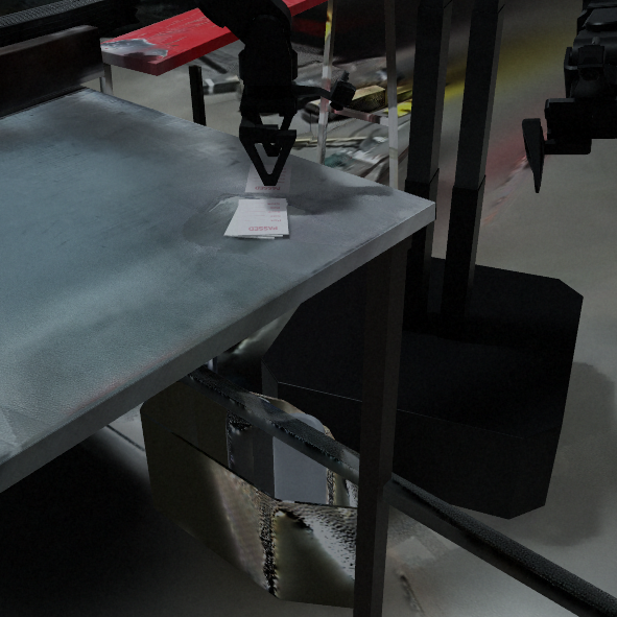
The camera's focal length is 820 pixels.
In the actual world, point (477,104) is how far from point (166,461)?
Around 0.88 m, point to point.

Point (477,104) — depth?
1.46 m, roughly.

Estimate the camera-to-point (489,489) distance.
The camera is 1.57 m from point (489,489).

